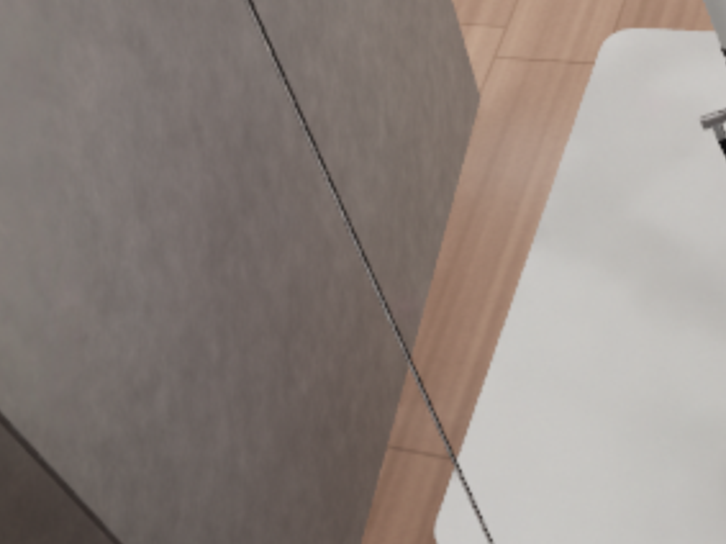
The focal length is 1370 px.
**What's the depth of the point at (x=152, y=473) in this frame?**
The camera is separated from the point at (x=152, y=473) by 4.5 ft.

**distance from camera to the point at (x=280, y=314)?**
The range from the camera to the point at (x=280, y=314) is 5.5 ft.

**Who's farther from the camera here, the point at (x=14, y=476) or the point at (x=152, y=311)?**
Out of the point at (x=14, y=476) and the point at (x=152, y=311), the one further from the camera is the point at (x=152, y=311).

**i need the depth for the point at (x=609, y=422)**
The point at (x=609, y=422) lies at roughly 3.7 ft from the camera.

